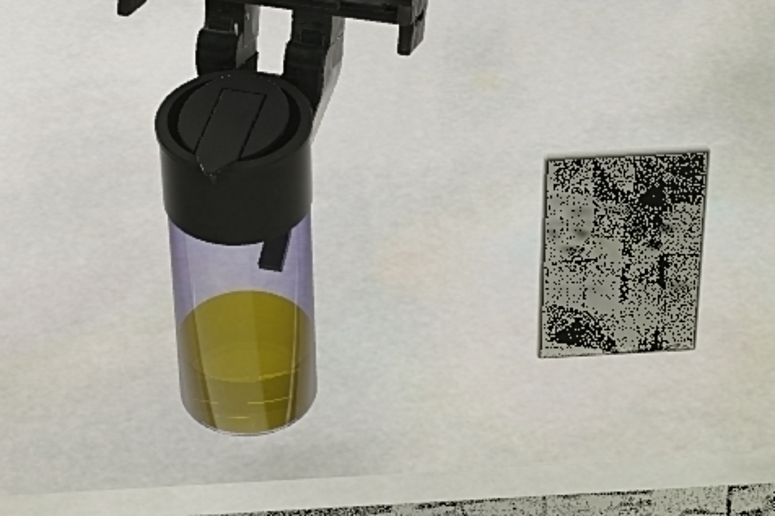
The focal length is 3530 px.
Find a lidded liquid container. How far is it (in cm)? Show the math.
Pixel: (256, 344)
Opposite edges: (175, 328), (314, 320)
Span in the image = √((314 - 175)² + (328 - 320)²) = 139 px
Real span ≈ 6.8 cm
Depth = focal length × real span / span in the image = 3530 × 6.8 / 139 = 172.7 cm
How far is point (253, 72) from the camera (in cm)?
168.2
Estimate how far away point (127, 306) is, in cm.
189.3
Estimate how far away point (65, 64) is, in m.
2.062
